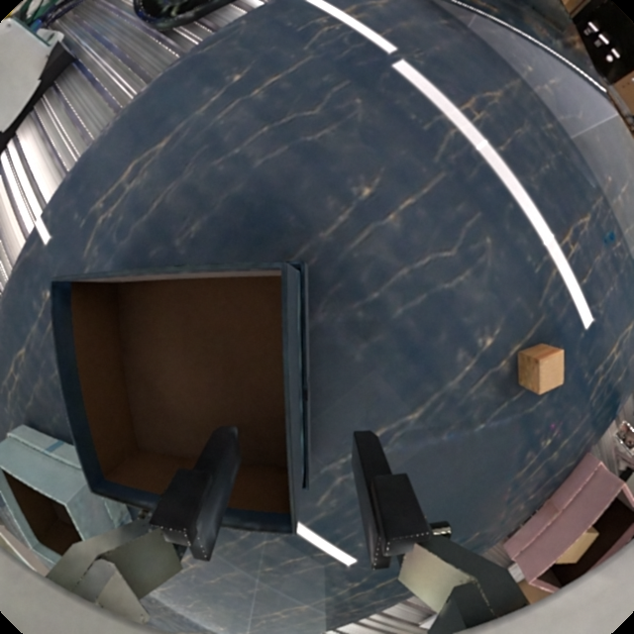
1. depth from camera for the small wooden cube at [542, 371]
~17.9 cm
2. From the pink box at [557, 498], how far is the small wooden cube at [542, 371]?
~20.1 cm
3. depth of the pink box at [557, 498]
~21.7 cm
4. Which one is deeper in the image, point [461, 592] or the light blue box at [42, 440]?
The light blue box at [42, 440]
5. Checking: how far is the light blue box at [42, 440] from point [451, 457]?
~40.5 cm
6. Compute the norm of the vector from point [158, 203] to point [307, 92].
~14.3 cm
